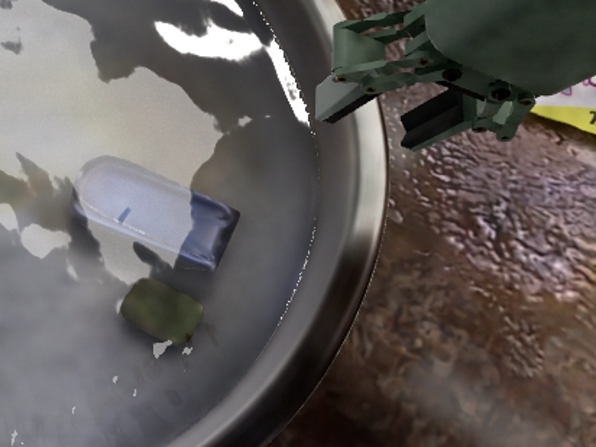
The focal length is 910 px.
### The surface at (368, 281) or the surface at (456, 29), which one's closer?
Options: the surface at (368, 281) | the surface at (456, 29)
the surface at (456, 29)

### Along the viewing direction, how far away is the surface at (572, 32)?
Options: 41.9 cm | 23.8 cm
41.9 cm

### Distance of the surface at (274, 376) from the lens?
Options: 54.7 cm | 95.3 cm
54.7 cm

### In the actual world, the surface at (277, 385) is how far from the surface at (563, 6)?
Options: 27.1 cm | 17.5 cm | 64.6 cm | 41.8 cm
27.1 cm

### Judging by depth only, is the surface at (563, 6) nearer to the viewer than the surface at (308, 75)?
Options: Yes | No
Yes

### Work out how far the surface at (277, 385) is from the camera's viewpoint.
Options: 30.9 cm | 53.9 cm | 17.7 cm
53.9 cm

